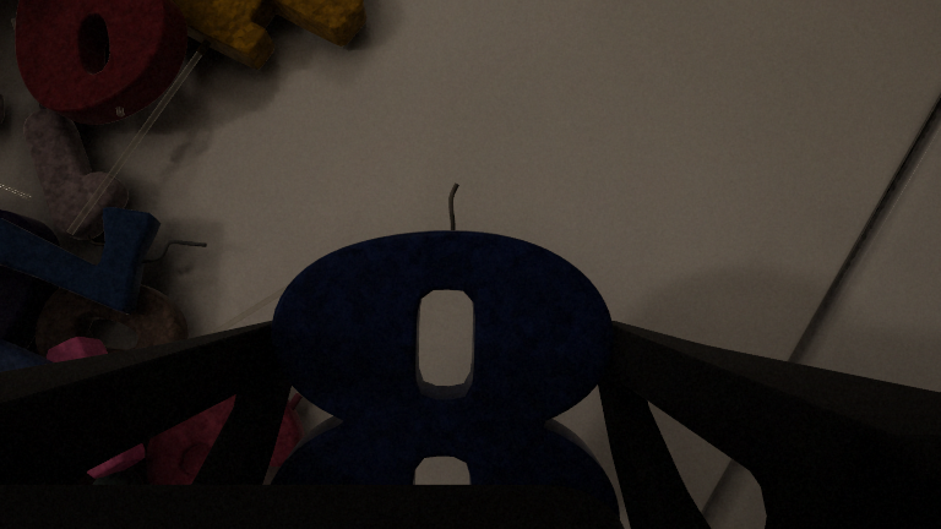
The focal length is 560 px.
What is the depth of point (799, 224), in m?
0.193
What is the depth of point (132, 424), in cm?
6.6
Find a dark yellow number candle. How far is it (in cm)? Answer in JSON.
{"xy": [228, 31], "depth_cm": 19.1}
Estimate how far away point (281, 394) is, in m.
0.111
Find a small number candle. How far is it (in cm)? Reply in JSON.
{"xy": [77, 181], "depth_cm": 18.6}
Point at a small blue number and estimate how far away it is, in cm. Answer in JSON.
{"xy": [47, 257], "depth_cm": 16.8}
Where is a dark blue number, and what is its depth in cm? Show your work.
Location: (332, 323)
Opposite edges: (272, 324), (611, 358)
Apparent size = sqrt((611 - 272)**2 + (358 - 324)**2) = 341 px
Physical size ~ 6.3 cm
Distance = focal length * physical size / apparent size = 560 * 6.3 / 341 = 10.3 cm
